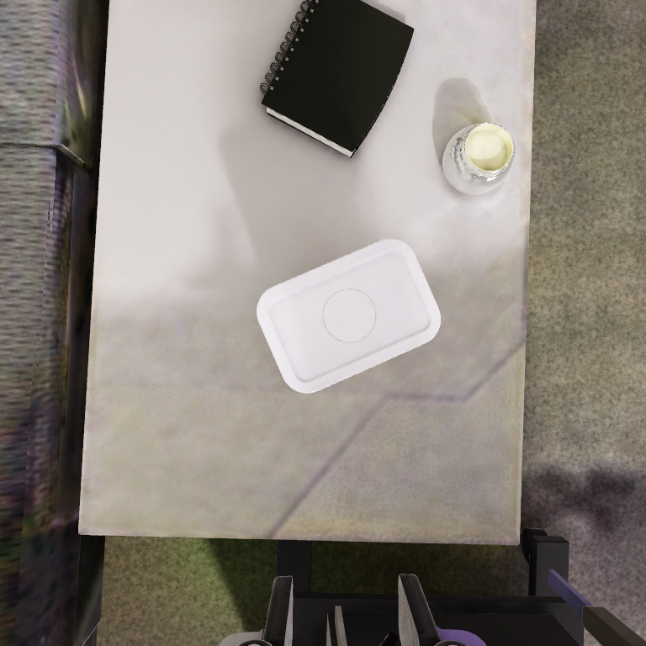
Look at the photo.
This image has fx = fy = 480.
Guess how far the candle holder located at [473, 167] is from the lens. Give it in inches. Around 21.8 inches.
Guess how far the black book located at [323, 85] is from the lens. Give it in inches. Around 23.2 inches.
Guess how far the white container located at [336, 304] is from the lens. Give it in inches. Around 17.4 inches.
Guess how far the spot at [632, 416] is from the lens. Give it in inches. Around 42.4 inches.
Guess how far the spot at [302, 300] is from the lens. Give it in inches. Around 17.4 inches.
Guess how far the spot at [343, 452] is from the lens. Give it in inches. Around 23.6 inches.
